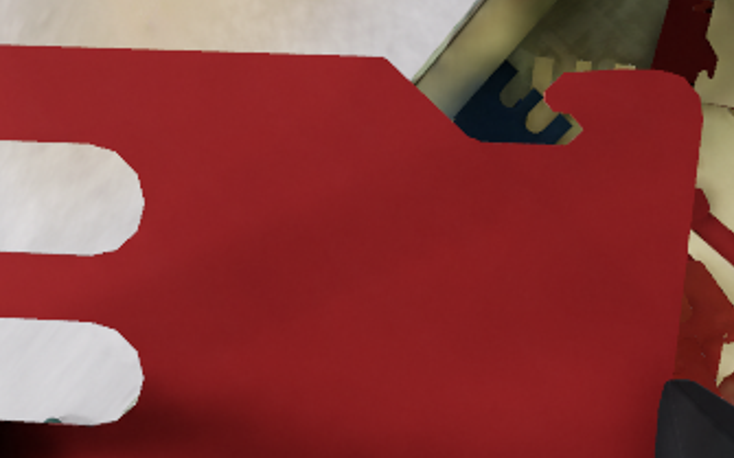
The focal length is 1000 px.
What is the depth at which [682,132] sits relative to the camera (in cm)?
11.1

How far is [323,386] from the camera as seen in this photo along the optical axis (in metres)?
0.115

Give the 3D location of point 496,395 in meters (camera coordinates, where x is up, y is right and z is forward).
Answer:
(-0.019, 0.015, 0.116)

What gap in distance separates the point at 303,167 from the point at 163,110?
0.017m

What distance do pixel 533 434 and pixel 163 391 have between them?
0.043 meters

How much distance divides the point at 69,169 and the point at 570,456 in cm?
75.6

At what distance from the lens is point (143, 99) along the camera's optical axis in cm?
11.0

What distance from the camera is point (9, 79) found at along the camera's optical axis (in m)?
0.109

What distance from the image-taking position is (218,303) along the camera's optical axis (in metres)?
0.114

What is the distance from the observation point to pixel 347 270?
0.113m

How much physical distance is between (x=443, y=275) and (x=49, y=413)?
2.951 feet

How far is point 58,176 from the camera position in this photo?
82.5 cm

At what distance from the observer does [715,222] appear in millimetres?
579

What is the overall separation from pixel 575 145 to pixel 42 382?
2.927 ft

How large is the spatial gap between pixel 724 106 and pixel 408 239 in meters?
0.492

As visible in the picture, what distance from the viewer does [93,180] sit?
2.669 ft

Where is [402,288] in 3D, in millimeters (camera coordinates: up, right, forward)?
(-7, 4, 114)

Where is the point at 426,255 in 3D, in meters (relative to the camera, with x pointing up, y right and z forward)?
(-0.003, 0.006, 0.113)
